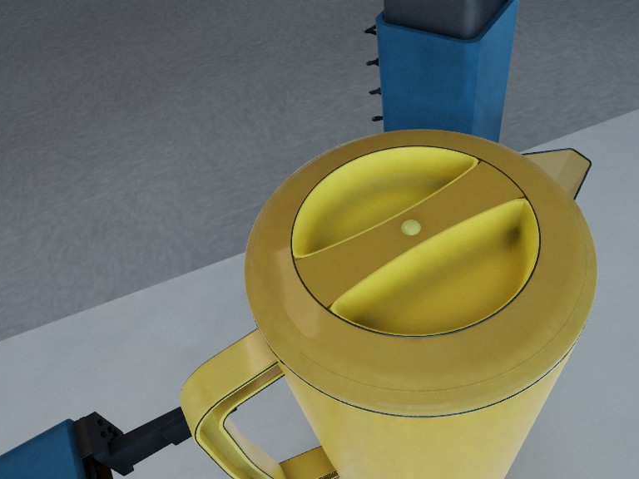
What's the camera depth reading for the yellow jug lid at (482, 271) in centimetres? Use a full sentence.
In camera coordinates, the yellow jug lid at (482, 271) has a depth of 22.1 cm.
Is distance camera to the spot at (354, 362) smaller than 9.6 cm? Write 1 for yes and 0 for no.
0
How far away from the viewer does the spot at (219, 284) sit in centimetres? Use a full sentence.
The spot at (219, 284) lies at roughly 55.5 cm from the camera.
depth of the spot at (321, 360)
Answer in centimetres. Use a full sentence.
The estimated depth of the spot at (321, 360) from the camera is 19.0 cm.
What's the depth to the spot at (619, 224) in centimetres? Use a full sentence.
The spot at (619, 224) appears at a camera distance of 52.4 cm.
